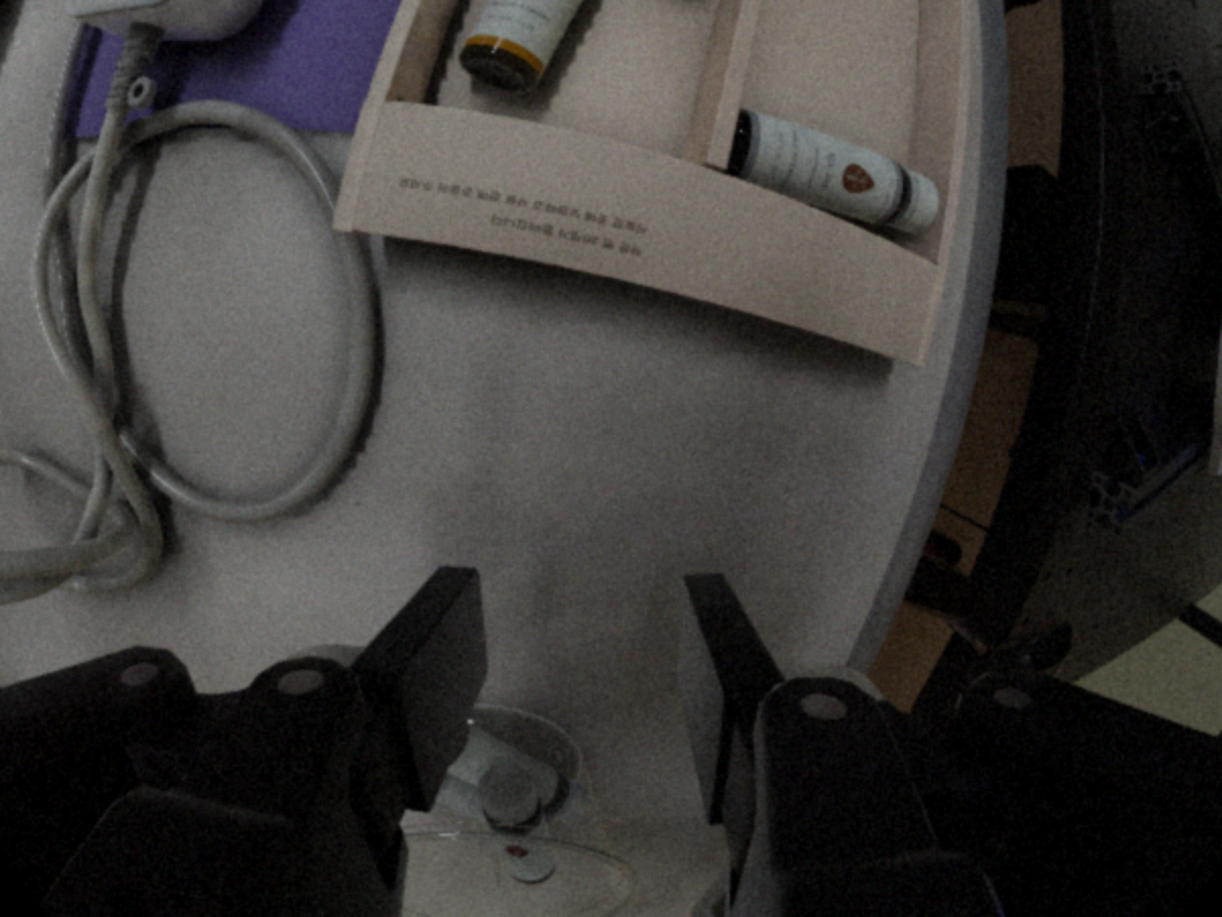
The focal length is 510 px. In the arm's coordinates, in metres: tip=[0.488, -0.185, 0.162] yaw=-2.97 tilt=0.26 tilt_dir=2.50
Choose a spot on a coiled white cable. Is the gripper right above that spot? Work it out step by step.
Coiled white cable: at (66, 354)
Spot straight below the gripper: (548, 458)
Offset right in the picture: about -0.164 m
Offset up in the picture: about 0.051 m
Picture right, in the arm's axes = (cos(yaw), sin(yaw)) = (cos(-2.97), sin(-2.97)) = (-0.985, -0.171)
Picture up, in the arm's axes = (-sin(yaw), cos(yaw)) = (0.171, -0.985)
Move = offset right * picture right + offset up * picture up = -0.164 * (-0.985, -0.171) + 0.051 * (0.171, -0.985) = (0.170, -0.022) m
Target = tip + move = (0.488, -0.185) + (0.170, -0.022) = (0.658, -0.207) m
Distance to move = sqrt(0.170^2 + (-0.022)^2) = 0.171 m
Lined up (within 0.02 m)? 0.171 >= 0.02, so no
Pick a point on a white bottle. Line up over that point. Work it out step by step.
White bottle: at (493, 45)
Spot straight below the gripper: (548, 458)
Offset right in the picture: about -0.015 m
Offset up in the picture: about 0.121 m
Picture right, in the arm's axes = (cos(yaw), sin(yaw)) = (cos(-2.97), sin(-2.97)) = (-0.985, -0.171)
Picture up, in the arm's axes = (-sin(yaw), cos(yaw)) = (0.171, -0.985)
Move = offset right * picture right + offset up * picture up = -0.015 * (-0.985, -0.171) + 0.121 * (0.171, -0.985) = (0.035, -0.117) m
Target = tip + move = (0.488, -0.185) + (0.035, -0.117) = (0.523, -0.302) m
Distance to move = sqrt(0.035^2 + (-0.117)^2) = 0.122 m
Lined up before the move (within 0.02 m)? 0.122 >= 0.02, so no
